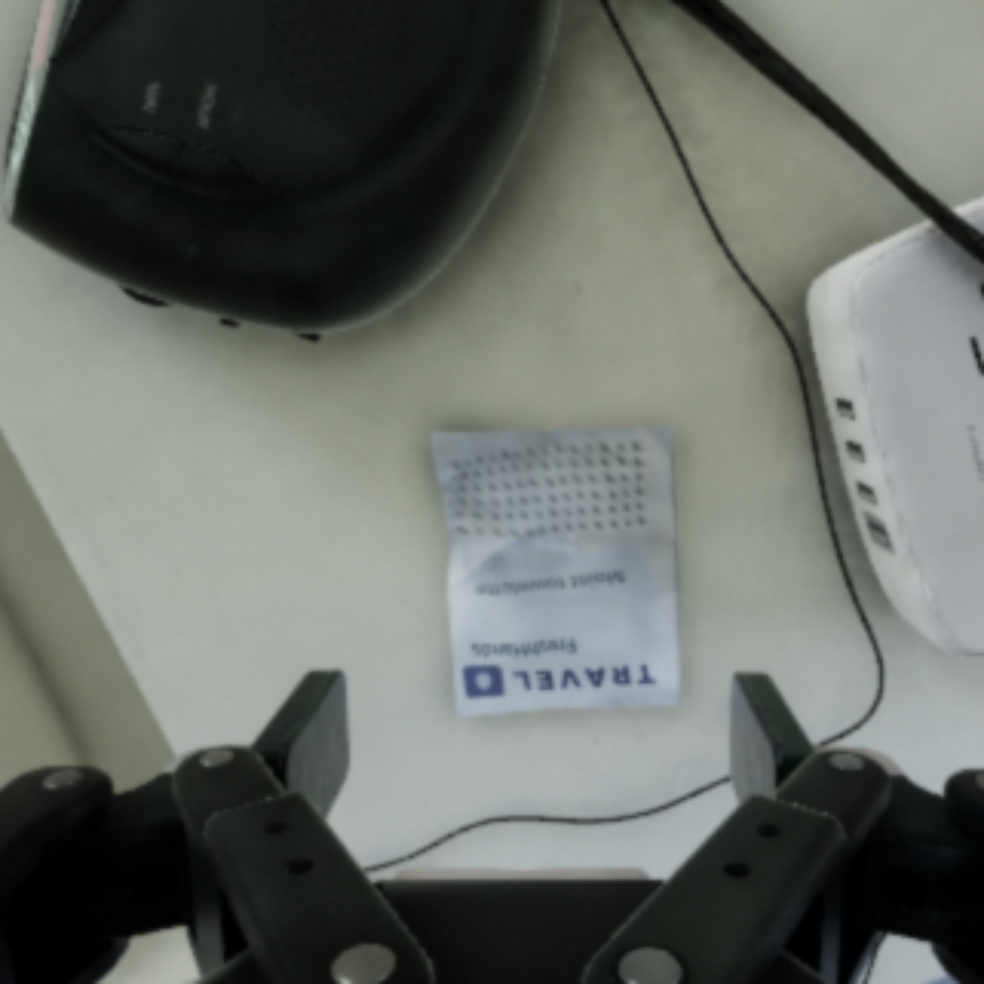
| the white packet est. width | 0.060 m. |
